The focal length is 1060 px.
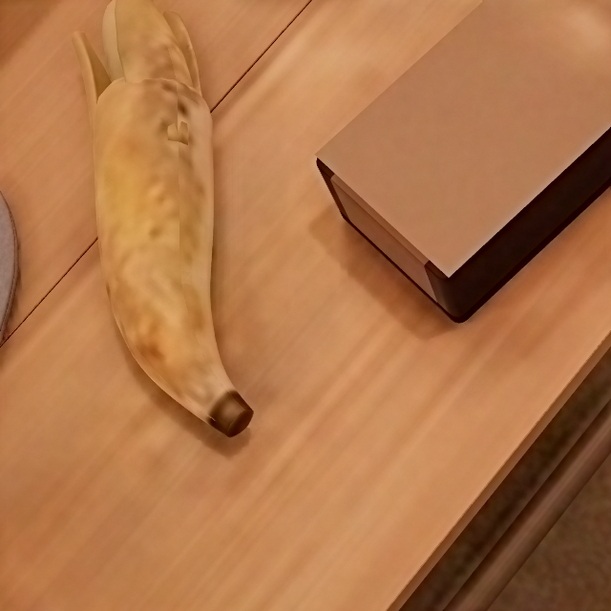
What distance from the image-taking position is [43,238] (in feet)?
1.15

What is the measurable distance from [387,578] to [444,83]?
0.441 ft

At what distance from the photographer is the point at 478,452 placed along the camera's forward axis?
0.946 feet

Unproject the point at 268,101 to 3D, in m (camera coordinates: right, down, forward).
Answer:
(-0.012, -0.067, 0.347)

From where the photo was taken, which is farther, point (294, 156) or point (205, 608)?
point (294, 156)

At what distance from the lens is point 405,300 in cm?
31.0

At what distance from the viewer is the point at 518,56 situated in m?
0.29

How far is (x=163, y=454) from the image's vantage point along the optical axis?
31.1cm

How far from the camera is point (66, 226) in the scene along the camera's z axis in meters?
0.35

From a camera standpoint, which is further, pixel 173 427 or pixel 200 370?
pixel 173 427

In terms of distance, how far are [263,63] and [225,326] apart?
0.09 m

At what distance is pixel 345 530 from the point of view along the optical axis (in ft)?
0.95

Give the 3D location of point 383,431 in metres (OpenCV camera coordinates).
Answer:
(0.022, 0.035, 0.297)

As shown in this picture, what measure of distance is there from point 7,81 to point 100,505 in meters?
0.16

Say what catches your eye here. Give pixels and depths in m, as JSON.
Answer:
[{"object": "yellow banana", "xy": [167, 326], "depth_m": 0.294}]

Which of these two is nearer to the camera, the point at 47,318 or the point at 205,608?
the point at 205,608

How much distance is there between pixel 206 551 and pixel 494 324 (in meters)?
0.10

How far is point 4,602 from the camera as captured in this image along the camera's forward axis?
0.31 metres
